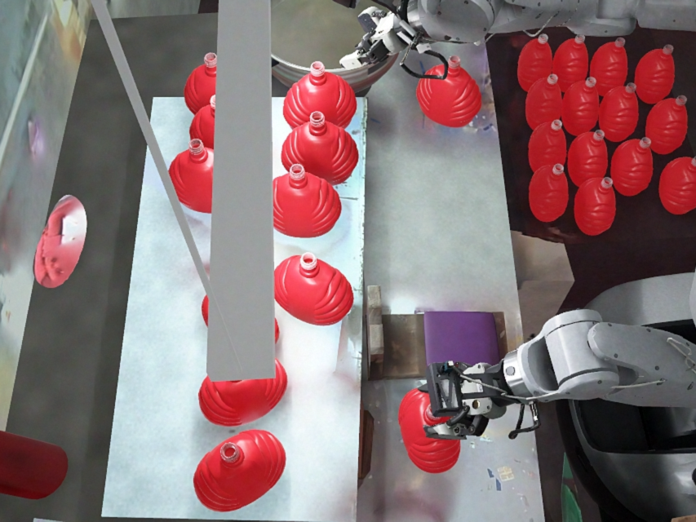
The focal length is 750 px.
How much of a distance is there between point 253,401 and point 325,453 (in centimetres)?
14.6

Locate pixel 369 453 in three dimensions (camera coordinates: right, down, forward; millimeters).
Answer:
(35, 316, 1226)

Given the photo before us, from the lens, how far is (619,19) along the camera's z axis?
118.2cm

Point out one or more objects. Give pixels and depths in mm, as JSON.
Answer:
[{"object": "red bottle", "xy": [6, 457], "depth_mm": 1072}]

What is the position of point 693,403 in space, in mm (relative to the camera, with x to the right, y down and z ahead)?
(454, 188, 993)

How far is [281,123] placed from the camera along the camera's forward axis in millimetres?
1435

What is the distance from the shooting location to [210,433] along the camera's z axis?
1146 mm

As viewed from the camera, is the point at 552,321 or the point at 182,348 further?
the point at 182,348

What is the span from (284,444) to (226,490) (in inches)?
5.96

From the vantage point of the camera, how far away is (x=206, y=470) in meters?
1.008

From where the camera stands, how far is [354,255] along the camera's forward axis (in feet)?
4.245

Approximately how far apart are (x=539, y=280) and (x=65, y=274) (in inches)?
37.03

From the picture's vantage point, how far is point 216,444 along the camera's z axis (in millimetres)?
1138

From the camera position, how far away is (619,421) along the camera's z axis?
179.0cm

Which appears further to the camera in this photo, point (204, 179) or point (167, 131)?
point (167, 131)

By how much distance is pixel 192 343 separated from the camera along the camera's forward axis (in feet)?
3.993

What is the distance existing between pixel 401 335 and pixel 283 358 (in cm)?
22.9

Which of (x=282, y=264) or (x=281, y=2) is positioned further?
(x=281, y=2)
